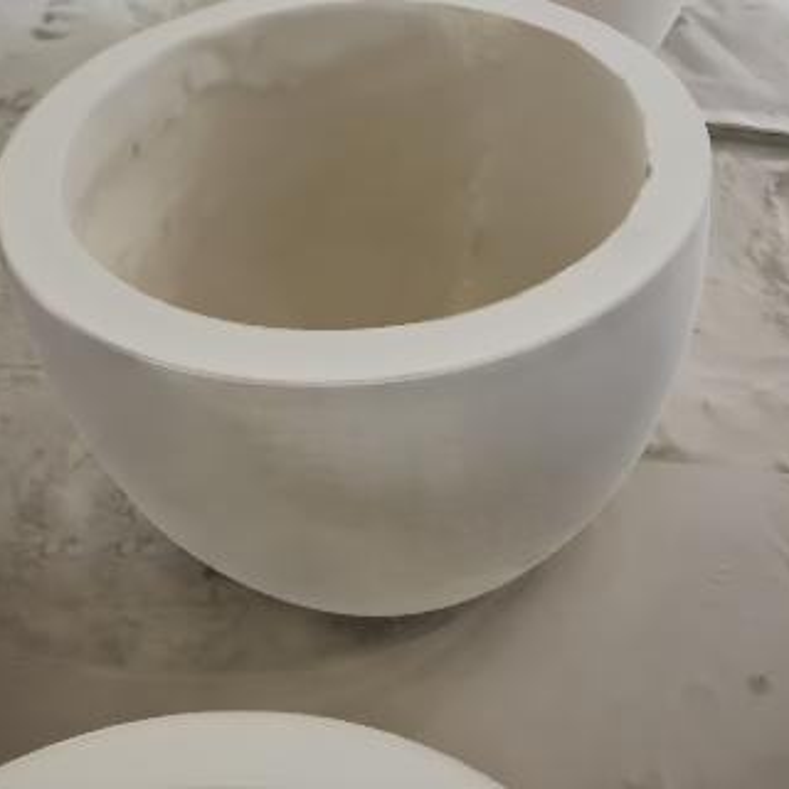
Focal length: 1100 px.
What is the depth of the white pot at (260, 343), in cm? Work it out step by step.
True size ≈ 19.1 cm
Edge pixels: (17, 308), (697, 308)
Size in the image = 697 − 17 = 680 px
Depth = focal length × true size ÷ size in the image = 1100 × 19.1 ÷ 680 = 30.9 cm
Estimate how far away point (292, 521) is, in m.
0.311
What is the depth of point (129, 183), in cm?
40.0
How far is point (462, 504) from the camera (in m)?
0.312
